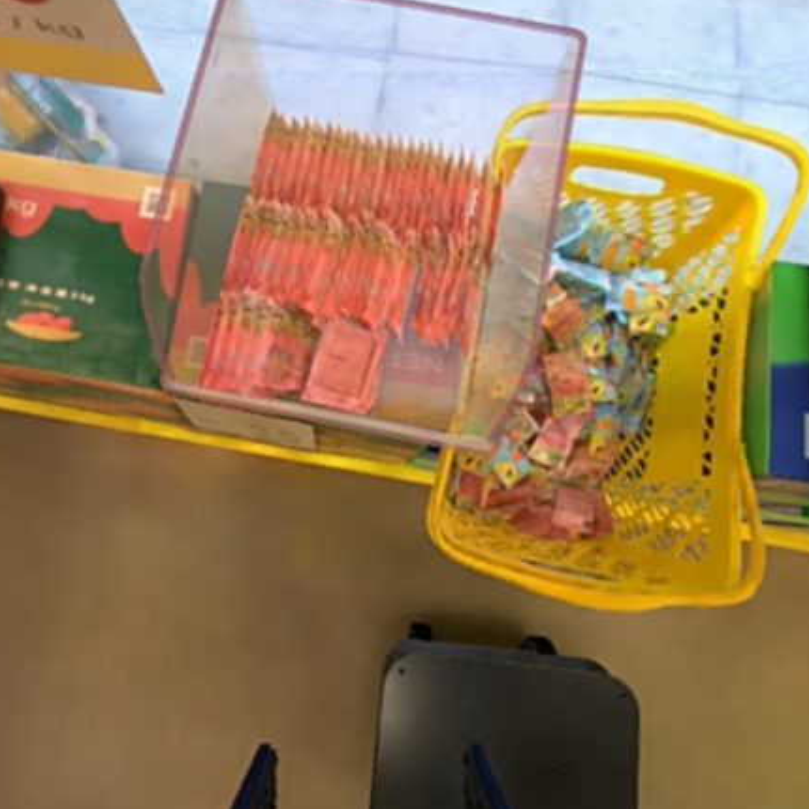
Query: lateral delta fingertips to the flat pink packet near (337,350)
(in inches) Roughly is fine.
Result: left 1in
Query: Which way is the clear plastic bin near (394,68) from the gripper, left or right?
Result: right
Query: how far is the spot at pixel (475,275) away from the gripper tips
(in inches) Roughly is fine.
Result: about 14in
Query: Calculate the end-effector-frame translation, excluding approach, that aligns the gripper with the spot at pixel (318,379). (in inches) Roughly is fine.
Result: left 2in, up 7in
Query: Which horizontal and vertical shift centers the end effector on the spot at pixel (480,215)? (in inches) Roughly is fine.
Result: right 4in, up 13in
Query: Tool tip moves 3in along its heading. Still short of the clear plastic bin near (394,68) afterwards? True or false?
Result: true
